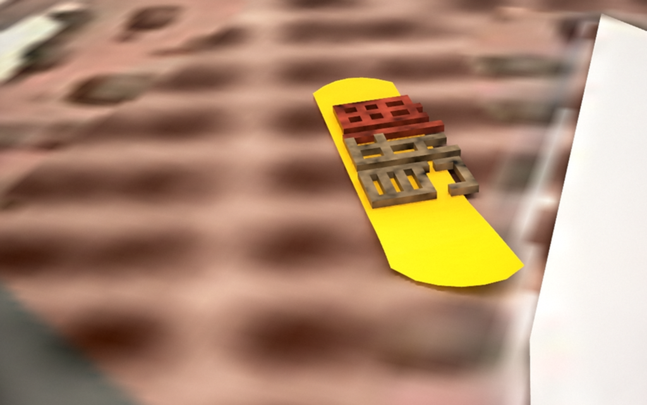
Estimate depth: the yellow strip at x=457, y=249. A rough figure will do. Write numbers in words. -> twenty-one centimetres
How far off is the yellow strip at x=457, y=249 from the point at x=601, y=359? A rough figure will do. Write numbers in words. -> four centimetres
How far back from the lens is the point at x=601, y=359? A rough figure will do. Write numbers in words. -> eighteen centimetres
